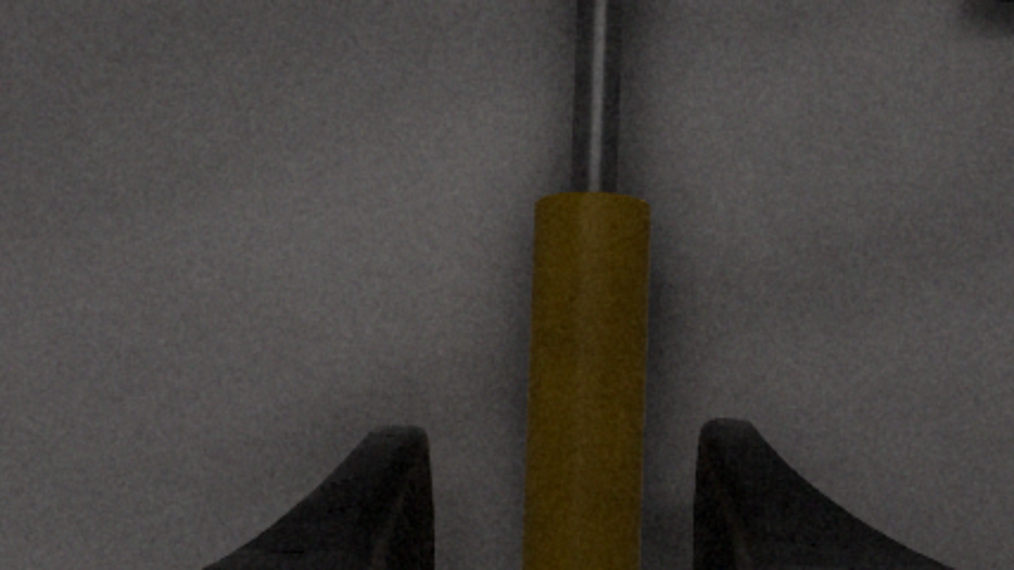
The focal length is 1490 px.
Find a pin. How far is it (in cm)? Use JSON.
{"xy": [606, 276], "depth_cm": 18.3}
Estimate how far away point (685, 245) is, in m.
0.199
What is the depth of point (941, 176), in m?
0.200
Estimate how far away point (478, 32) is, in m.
0.201
